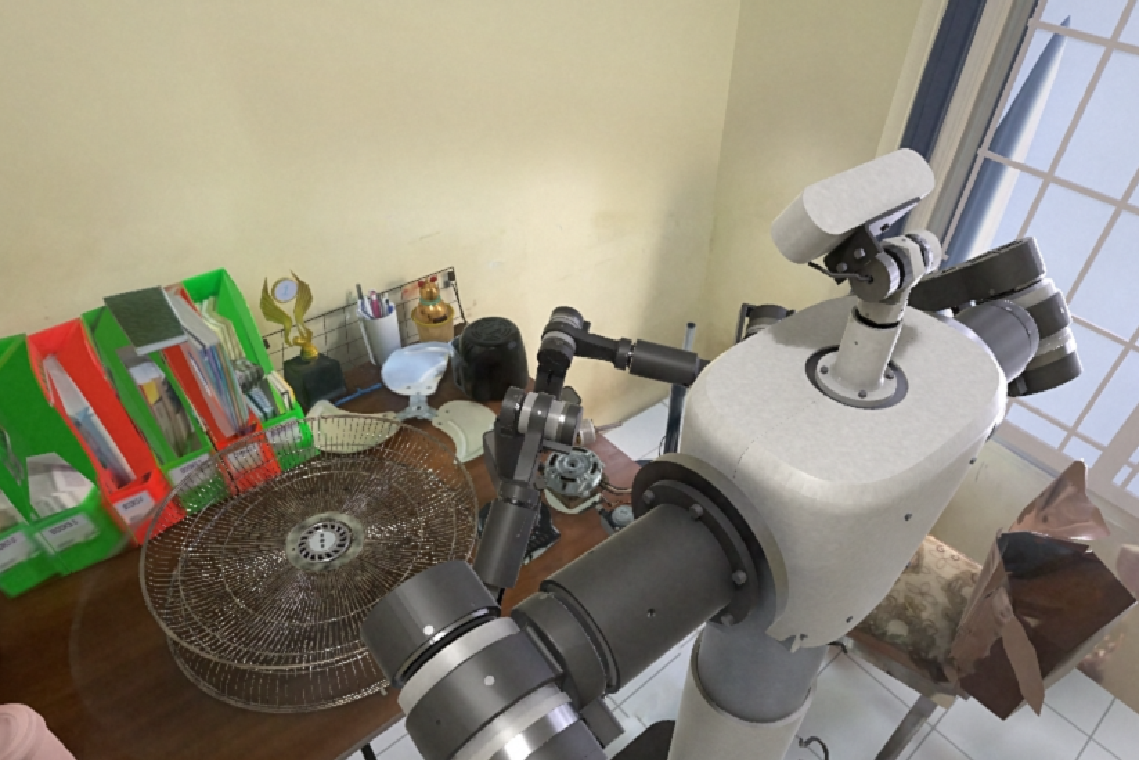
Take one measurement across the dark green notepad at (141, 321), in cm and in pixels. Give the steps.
True size ~ 9.1 cm
Edge pixels: (123, 331), (172, 304)
Apparent size = sqrt((172 - 123)**2 + (331 - 304)**2) = 56 px
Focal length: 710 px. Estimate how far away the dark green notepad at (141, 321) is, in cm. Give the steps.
Distance from the camera = focal length * true size / apparent size = 710 * 9.1 / 56 = 115.4 cm
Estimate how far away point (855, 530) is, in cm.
56.5
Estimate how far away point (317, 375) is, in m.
1.46
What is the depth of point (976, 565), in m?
1.62
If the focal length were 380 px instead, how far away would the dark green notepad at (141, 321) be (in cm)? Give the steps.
Distance from the camera = focal length * true size / apparent size = 380 * 9.1 / 56 = 61.8 cm
